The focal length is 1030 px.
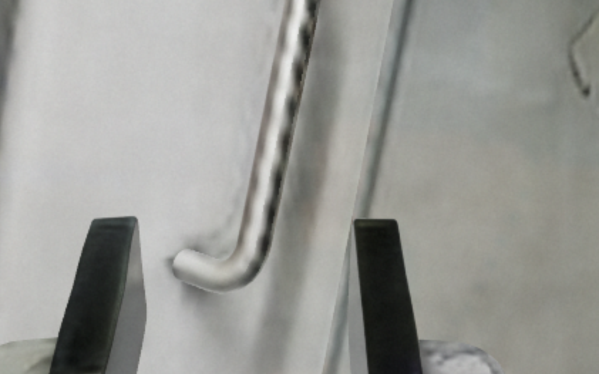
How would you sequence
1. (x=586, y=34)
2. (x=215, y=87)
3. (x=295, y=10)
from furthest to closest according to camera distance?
(x=586, y=34)
(x=215, y=87)
(x=295, y=10)

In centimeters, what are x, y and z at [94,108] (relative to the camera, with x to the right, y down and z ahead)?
(-4.7, -1.8, 23.7)

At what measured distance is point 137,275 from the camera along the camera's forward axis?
0.525ft

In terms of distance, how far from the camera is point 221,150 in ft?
0.90

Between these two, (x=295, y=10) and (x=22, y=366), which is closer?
(x=22, y=366)

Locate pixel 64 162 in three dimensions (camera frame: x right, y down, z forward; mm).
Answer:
(-53, -6, 234)

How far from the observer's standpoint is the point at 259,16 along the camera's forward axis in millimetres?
273

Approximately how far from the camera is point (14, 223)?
22.6cm

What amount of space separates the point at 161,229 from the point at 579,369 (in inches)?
12.67

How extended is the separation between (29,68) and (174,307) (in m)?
0.08

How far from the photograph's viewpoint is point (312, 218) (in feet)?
1.02

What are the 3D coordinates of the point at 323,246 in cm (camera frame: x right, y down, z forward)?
(0.7, 1.8, 31.8)

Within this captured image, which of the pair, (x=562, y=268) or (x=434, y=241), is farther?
(x=562, y=268)

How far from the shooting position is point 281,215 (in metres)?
0.30

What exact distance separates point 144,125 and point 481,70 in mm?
168

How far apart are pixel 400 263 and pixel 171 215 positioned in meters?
0.12

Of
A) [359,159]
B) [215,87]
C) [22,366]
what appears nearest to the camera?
[22,366]

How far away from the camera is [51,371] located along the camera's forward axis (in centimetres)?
13.2

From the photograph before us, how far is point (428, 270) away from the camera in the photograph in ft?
1.25

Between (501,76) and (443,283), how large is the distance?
8.2cm

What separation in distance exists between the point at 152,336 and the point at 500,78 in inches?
7.31

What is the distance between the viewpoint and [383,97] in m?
0.33

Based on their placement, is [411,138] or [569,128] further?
[569,128]
